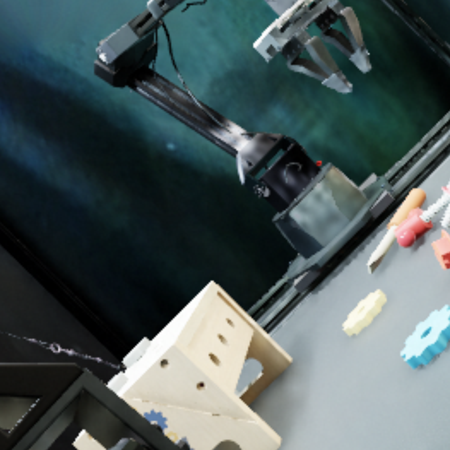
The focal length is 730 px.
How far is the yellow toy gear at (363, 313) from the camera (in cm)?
71.6
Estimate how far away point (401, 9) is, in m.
1.195
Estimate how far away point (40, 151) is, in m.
1.239
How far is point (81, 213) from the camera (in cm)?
124.5
